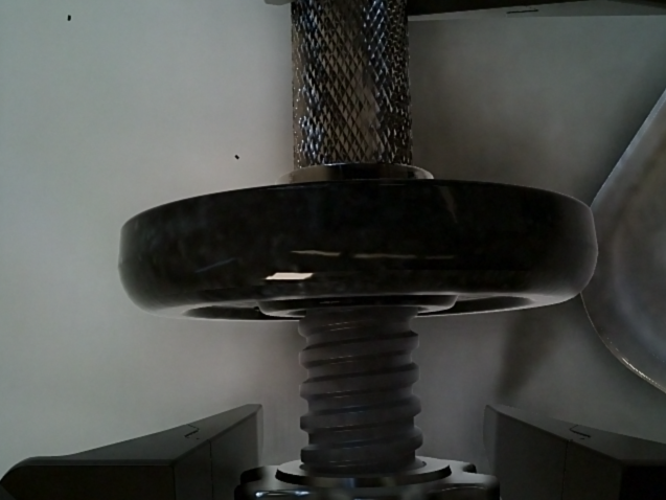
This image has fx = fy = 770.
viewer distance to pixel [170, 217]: 12.4cm
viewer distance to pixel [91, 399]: 21.5cm
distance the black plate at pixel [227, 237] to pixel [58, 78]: 12.5cm
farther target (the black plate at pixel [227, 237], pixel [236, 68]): pixel [236, 68]
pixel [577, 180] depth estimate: 20.0cm
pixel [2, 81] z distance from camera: 21.8cm
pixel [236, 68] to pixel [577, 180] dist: 9.5cm
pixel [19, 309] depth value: 21.8cm
